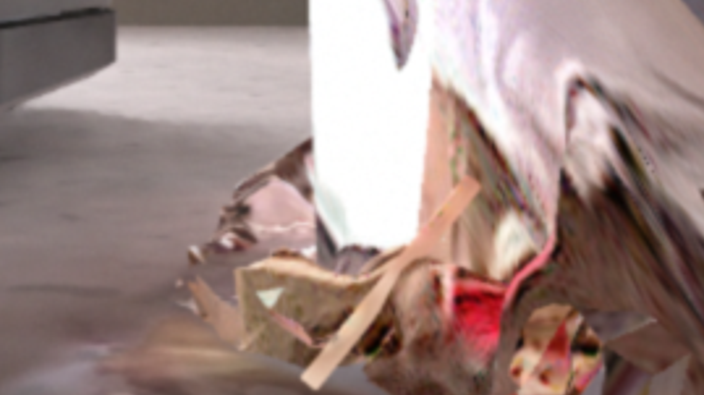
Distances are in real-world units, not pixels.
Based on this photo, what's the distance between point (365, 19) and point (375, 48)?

12 millimetres

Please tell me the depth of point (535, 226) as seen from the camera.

393 millimetres

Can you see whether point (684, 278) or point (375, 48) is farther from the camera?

point (375, 48)

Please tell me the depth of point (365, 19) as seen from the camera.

485 millimetres

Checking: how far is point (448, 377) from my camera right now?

367 millimetres

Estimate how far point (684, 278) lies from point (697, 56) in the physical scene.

94 millimetres

